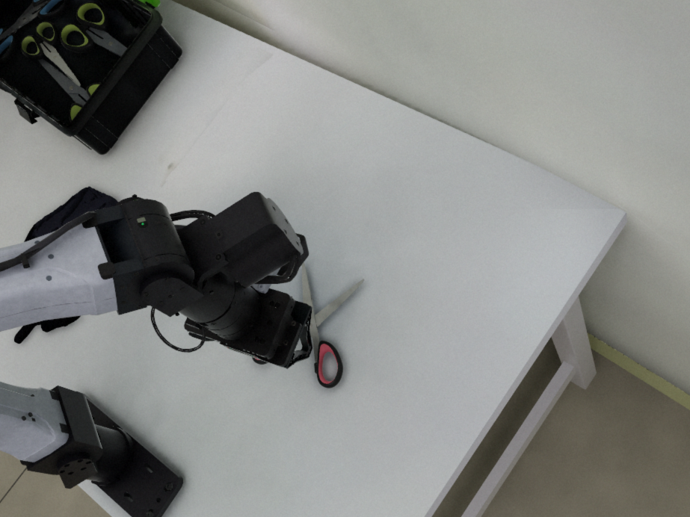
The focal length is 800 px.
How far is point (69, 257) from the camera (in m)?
0.596
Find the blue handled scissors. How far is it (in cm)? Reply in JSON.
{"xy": [13, 40], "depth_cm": 122.1}
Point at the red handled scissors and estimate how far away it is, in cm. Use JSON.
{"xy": [321, 347], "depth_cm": 89.3}
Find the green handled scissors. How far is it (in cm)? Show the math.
Position in the image: (112, 45)
Opposite edges: (66, 49), (109, 26)
Apparent size = sqrt((109 - 66)**2 + (49 - 26)**2) = 49 px
True size ~ 7.4 cm
Depth = focal length * true size / apparent size = 800 * 7.4 / 49 = 120.8 cm
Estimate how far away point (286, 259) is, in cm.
68.6
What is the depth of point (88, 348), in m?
1.019
